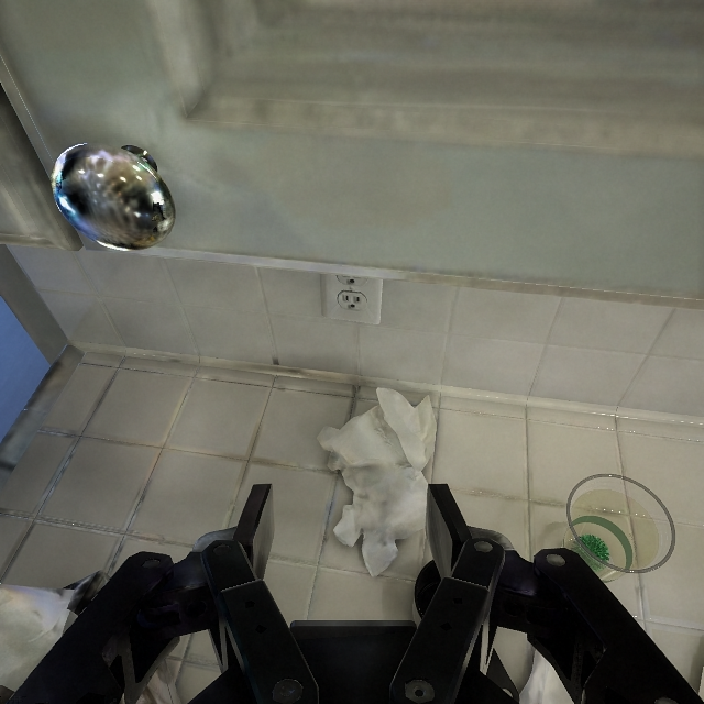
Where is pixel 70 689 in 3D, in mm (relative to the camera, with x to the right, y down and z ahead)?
(-57, 69, 114)

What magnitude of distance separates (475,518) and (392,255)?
0.52 metres

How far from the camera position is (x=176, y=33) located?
0.458ft

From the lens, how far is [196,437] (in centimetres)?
71.3

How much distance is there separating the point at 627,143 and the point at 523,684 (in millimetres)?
543

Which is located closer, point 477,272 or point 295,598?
point 477,272

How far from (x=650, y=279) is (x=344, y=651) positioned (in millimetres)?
134

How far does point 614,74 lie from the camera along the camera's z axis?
0.13m

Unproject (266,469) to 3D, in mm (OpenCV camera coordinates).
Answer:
(-104, 142, 682)

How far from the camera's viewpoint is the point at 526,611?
157 millimetres

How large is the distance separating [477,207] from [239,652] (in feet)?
0.42

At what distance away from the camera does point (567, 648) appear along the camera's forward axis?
153mm

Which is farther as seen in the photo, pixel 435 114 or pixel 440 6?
pixel 435 114

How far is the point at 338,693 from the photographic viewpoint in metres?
0.12

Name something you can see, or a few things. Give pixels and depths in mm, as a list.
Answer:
- white crumpled paper (375, 450): 659 mm

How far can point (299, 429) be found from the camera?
2.350 ft

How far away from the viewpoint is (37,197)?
0.630 feet

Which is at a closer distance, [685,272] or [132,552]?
[685,272]
